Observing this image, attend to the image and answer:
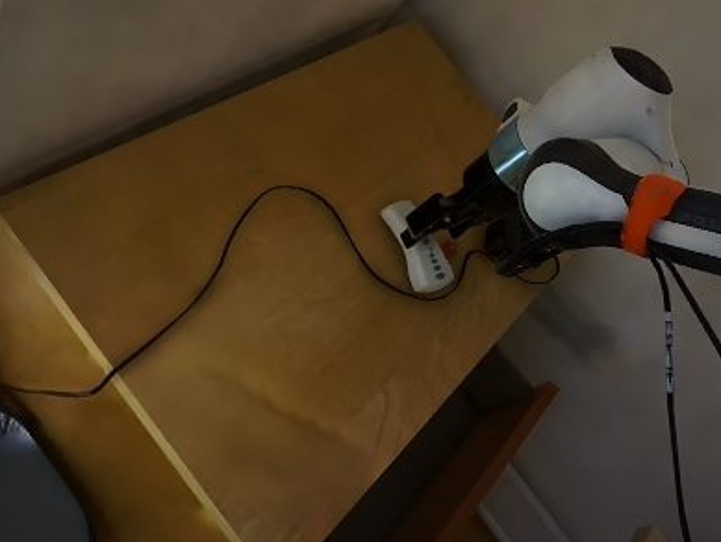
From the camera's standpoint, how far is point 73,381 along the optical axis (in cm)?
77.0

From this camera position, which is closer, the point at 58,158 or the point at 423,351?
the point at 58,158

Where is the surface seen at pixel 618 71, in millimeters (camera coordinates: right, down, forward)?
(238, -186, 665)

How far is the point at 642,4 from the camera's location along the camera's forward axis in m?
1.072

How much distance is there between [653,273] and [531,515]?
2.379ft

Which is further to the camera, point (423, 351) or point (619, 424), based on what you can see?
point (619, 424)

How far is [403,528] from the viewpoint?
1278 mm

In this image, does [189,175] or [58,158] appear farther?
[189,175]

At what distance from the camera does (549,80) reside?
1.212 meters

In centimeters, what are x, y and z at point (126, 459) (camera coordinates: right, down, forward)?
(-26.0, 20.8, 77.7)

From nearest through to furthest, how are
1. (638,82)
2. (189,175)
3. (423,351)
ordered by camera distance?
(638,82), (189,175), (423,351)

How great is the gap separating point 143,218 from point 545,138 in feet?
1.445

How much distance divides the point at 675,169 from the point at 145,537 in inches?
28.30

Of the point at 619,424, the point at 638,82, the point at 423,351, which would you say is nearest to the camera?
the point at 638,82

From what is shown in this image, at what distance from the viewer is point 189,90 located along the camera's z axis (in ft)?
2.909

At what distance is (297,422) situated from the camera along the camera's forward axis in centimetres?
77.0

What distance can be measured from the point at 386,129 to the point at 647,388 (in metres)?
0.738

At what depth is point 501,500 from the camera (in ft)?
5.749

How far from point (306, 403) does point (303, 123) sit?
1.297 feet

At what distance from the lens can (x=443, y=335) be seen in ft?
3.085

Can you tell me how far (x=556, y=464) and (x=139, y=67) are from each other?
1.284 m

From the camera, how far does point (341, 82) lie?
3.434ft

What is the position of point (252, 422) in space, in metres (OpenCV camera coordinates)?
(-0.114, 0.157, 0.742)
